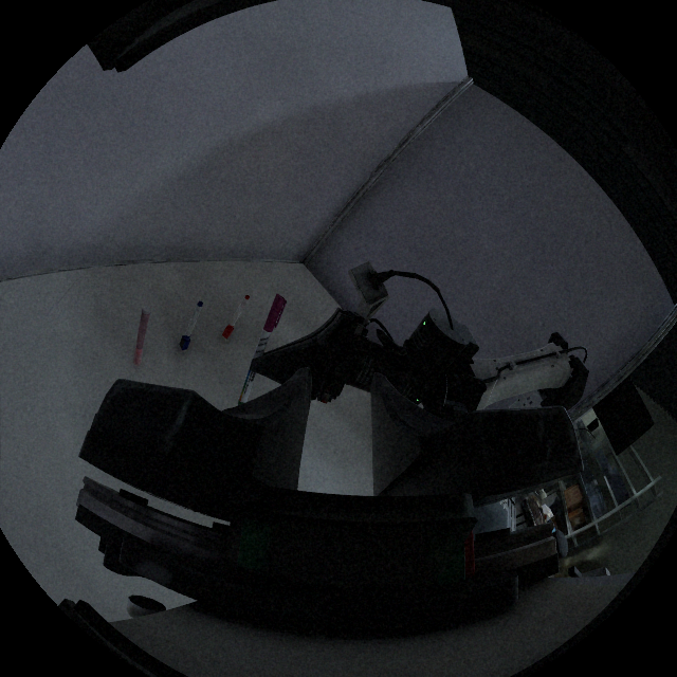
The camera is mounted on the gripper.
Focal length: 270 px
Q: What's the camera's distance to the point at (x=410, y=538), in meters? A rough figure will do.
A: The point at (x=410, y=538) sits about 0.02 meters away.
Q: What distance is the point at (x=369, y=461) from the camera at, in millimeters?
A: Roughly 513 millimeters from the viewpoint.
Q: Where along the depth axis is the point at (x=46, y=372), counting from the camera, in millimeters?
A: Looks like 203 millimeters.
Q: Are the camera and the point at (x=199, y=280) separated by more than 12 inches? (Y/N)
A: Y
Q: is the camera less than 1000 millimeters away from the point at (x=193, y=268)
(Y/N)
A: Y
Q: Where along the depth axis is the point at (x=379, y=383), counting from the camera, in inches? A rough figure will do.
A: The camera is 5 inches from the point at (x=379, y=383).
